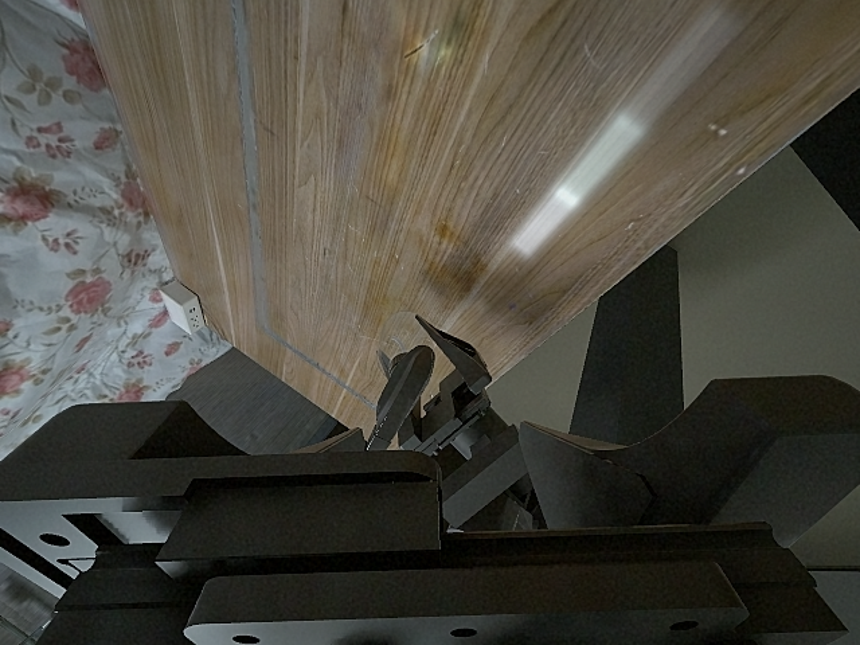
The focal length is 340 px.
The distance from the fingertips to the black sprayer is 0.11 m.
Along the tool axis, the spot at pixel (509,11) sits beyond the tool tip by 0.23 m.
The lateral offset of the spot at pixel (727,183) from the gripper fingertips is 0.22 m right.
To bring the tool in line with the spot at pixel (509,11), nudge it right.
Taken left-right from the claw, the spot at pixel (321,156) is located 0.13 m left.
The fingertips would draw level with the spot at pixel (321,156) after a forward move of 0.35 m.
